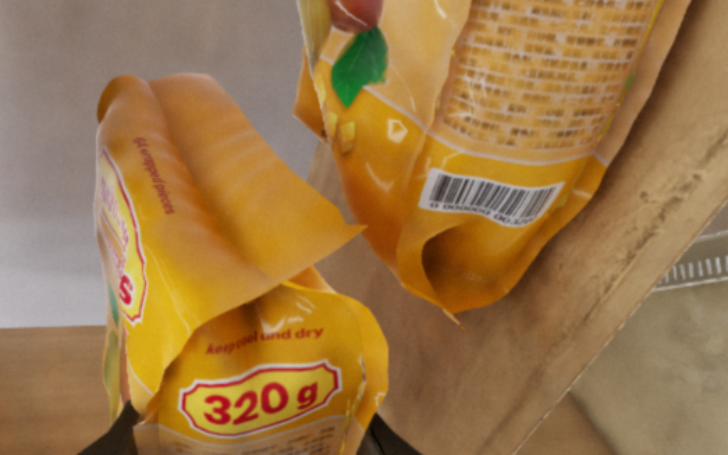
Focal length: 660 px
How far apart are the spot at pixel 572,285 and the orange candy bag at 234,295 in real space, point to point? Use a full sentence.
From the spot at pixel 572,285 to the orange candy bag at 234,295 it is 11.8 cm.
Measure the spot at pixel 131,316 to the spot at pixel 359,160, straight line. Use a full sentence.
As the crow flies, the spot at pixel 131,316 to the spot at pixel 359,160 is 8.1 cm.
delta depth the spot at pixel 255,216 vs the orange candy bag at 234,295? Use a full sentence.
The depth of the spot at pixel 255,216 minus the depth of the orange candy bag at 234,295 comes out to 2.5 cm.
If you stretched a string from the spot at pixel 255,216 straight to the spot at pixel 334,351, how long would it be? Use a full sentence.
The vector from the spot at pixel 255,216 to the spot at pixel 334,351 has a length of 3.9 cm.
